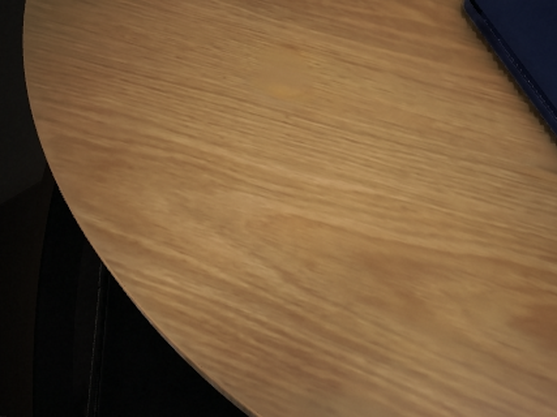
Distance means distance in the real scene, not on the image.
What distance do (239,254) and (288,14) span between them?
205mm

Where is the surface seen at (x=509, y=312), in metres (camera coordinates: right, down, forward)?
(0.125, 0.056, 0.284)

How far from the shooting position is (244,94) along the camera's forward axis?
36.8 cm

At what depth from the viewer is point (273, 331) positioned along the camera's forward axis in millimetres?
283

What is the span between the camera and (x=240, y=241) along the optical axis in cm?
31.1

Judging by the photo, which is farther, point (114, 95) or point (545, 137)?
point (114, 95)

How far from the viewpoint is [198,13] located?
1.349ft

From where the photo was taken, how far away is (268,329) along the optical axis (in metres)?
0.284

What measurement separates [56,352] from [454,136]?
0.393 m

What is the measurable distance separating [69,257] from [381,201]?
37.0 centimetres

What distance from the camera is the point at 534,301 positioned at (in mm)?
287

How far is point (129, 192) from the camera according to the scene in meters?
0.330

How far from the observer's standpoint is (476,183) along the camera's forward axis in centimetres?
32.6

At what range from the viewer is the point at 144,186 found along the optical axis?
332mm

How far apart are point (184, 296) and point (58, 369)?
263 millimetres

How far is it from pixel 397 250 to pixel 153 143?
0.170 metres

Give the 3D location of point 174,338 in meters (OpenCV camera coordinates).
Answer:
(-0.055, 0.069, 0.283)

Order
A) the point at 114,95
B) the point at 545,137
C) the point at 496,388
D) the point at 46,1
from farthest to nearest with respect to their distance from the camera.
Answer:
the point at 46,1 > the point at 114,95 > the point at 545,137 > the point at 496,388

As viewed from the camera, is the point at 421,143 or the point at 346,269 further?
the point at 421,143

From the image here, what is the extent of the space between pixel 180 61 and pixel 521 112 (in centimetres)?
23.9

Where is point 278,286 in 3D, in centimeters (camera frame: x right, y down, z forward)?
(0.0, 4.3, 29.6)

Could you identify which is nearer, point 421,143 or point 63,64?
point 421,143

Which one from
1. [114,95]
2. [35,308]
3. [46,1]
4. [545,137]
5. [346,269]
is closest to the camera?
[346,269]
